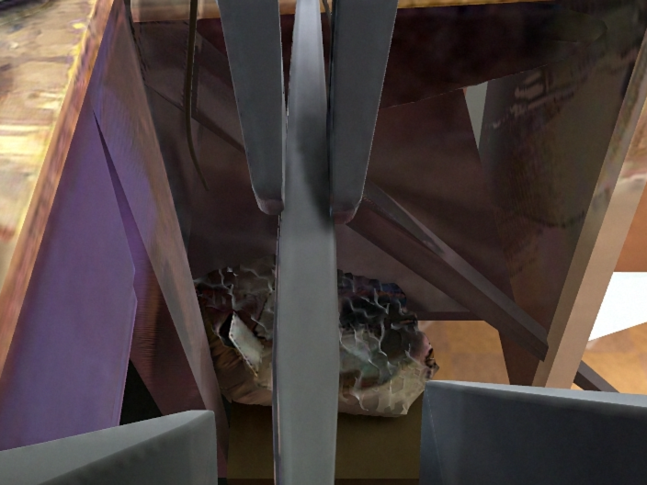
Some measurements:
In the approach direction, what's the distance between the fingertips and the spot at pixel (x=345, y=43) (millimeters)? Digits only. 23
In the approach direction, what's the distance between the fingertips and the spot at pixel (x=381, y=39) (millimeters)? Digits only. 23
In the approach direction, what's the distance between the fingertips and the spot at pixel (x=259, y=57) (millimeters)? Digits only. 21
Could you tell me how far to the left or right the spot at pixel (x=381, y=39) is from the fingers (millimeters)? 8 to the right
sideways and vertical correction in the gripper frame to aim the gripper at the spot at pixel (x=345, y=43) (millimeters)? 4 to the right, then 41 up
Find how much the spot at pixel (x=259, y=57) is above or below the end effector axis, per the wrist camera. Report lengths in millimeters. 40 up
